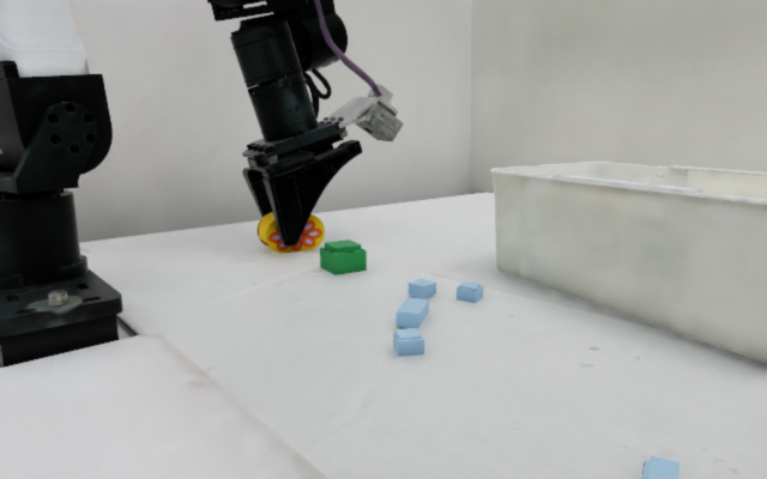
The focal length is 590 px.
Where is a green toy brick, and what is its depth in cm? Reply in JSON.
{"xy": [356, 260], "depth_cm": 53.0}
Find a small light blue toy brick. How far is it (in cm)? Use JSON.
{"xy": [408, 346], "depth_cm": 34.8}
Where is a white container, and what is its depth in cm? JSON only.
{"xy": [567, 237], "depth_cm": 45.1}
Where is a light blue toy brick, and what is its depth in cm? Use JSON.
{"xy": [409, 319], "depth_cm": 39.1}
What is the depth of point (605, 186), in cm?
41.1
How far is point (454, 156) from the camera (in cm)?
112.9
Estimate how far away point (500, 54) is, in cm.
106.6
